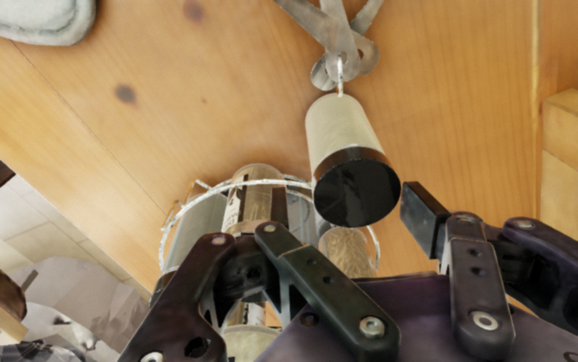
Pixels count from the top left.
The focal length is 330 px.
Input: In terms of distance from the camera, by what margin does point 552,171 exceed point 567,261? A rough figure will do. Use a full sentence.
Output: The front-to-back separation from point 567,261 back to point 552,171 is 6 inches.
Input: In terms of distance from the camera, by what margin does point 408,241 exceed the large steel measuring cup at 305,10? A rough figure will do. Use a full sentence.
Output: The front-to-back separation from the large steel measuring cup at 305,10 back to point 408,241 is 6 inches.
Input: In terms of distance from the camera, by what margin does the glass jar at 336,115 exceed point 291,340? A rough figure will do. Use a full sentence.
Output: The front-to-back separation from point 291,340 back to the glass jar at 336,115 is 5 inches.
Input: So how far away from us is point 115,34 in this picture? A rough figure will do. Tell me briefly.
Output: The range from the camera to point 115,34 is 8 inches.
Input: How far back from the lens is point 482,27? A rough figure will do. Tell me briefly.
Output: Point 482,27 sits 8 inches from the camera.
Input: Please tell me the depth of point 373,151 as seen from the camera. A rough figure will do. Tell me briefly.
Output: Measured from the camera, point 373,151 is 6 inches away.
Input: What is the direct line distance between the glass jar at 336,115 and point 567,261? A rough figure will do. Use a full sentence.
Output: The straight-line distance between the glass jar at 336,115 and point 567,261 is 5 inches.
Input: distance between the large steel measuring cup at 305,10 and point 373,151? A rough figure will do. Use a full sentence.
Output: The distance separating the large steel measuring cup at 305,10 and point 373,151 is roughly 3 inches.
